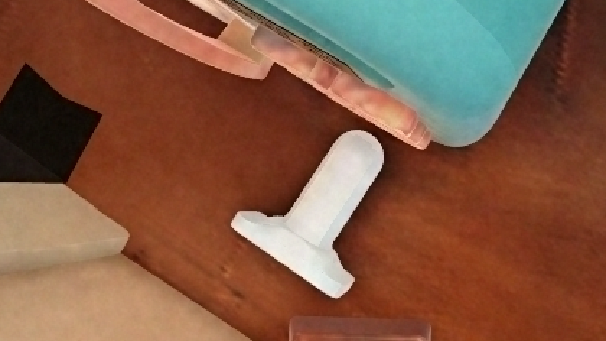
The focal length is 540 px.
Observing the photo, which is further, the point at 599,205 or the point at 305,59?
the point at 599,205

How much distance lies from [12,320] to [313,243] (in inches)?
3.57

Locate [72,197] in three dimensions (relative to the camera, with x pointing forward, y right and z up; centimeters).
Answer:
(23.9, -9.3, -1.2)

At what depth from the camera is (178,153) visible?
0.764 ft

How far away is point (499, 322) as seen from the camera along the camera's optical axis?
0.627 feet

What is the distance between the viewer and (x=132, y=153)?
23.9cm

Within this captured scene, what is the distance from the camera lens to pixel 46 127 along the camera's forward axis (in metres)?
0.251

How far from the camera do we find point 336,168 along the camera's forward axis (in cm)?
19.1

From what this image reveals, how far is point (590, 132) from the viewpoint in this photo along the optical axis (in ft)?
0.603

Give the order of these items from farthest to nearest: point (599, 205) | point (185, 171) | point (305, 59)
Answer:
point (185, 171) → point (599, 205) → point (305, 59)

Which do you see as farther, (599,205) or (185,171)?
(185,171)

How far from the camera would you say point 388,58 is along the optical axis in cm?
7.1

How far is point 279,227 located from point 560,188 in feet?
0.336

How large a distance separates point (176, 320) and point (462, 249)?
10.9cm

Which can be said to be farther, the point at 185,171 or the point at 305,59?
the point at 185,171

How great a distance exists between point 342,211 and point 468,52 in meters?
0.126

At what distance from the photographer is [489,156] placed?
0.195 metres

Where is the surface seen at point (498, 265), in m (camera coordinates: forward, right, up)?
(0.192, 0.073, -0.035)

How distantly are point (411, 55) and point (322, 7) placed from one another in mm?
13

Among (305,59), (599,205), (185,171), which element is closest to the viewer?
(305,59)

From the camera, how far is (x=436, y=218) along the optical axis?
0.656 ft

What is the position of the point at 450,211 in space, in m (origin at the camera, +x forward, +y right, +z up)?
(0.198, 0.056, -0.015)

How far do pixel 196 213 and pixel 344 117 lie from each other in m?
0.072
